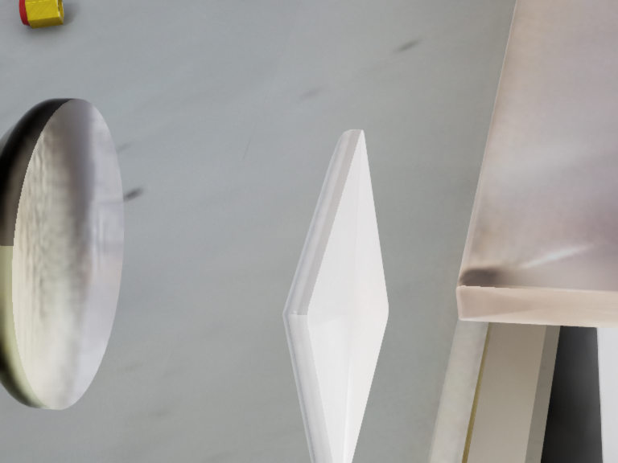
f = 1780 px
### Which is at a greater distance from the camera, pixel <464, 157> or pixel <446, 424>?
pixel <464, 157>

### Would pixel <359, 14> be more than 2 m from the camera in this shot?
Nope

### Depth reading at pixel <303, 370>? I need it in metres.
0.510

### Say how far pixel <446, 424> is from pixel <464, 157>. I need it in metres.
0.257

